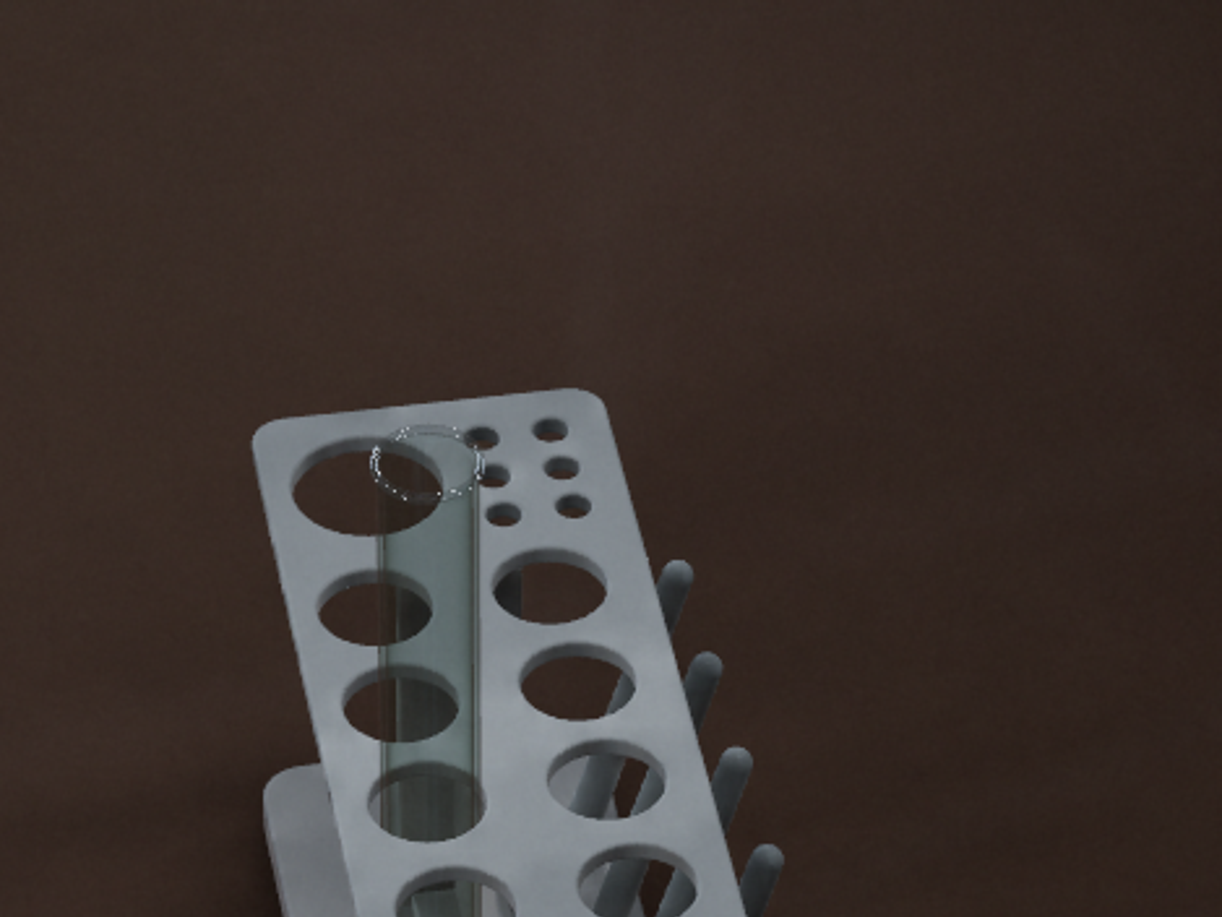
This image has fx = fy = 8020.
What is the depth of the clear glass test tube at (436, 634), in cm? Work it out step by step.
Real size ≈ 1.8 cm
Edge pixels: (377, 634), (479, 634)
Size in pixels = 479 - 377 = 102 px
Distance = focal length · real size / size in pixels = 8020 · 1.8 / 102 = 141.5 cm
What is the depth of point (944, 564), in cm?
166.5
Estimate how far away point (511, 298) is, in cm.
173.4
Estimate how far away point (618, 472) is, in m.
1.53
